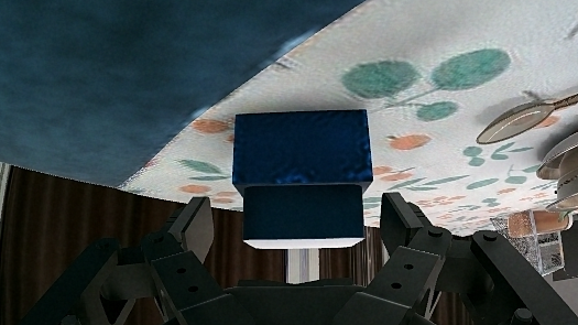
From the tips of the fingers, how far is it to the grey spoon (cm)? Leave out the unit.

13.2

Move the end effector until it points at pixel x=423, y=136 — how far in each direction, sideways and vertical (cm)? Leave out the unit. Use signs: + is left and down.

(-7.5, -2.5)

fingertips to pixel x=440, y=131 under 4.1 cm? Yes or no?

no

